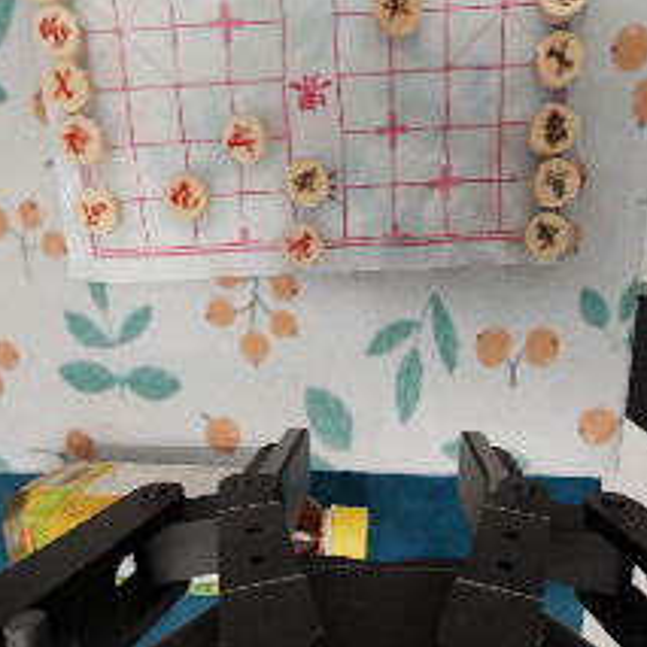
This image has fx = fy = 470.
**Question:** When you look at this picture and think about how far things are from the camera, which would you say is nearer, the spot at <171, 490> or the spot at <411, 83>?
**Answer:** spot at <171, 490>

**Question:** How far is the spot at <569, 74> located from the spot at <235, 116>? In cm, please. No need to be exact. Leave out the unit.
**Answer:** 18

**Question:** Tell me if the spot at <569, 74> is beyond 60cm from the camera.
**Answer:** no

**Question:** Would you say the spot at <323, 262> or the spot at <162, 605> is farther from the camera?
**Answer:** spot at <323, 262>

**Question:** please estimate depth for the spot at <235, 116>
In cm, please. No need to be exact. Leave out the unit.
**Answer:** 27

**Question:** Give me the range from the camera to the spot at <551, 98>. In cm, please. No need to be exact. Leave out the unit.
**Answer:** 25

**Question:** Not the pixel distance, the real one: how far is the spot at <171, 490> from the spot at <551, 98>? In cm, please. No need to be exact. Leave out the unit.
**Answer:** 27

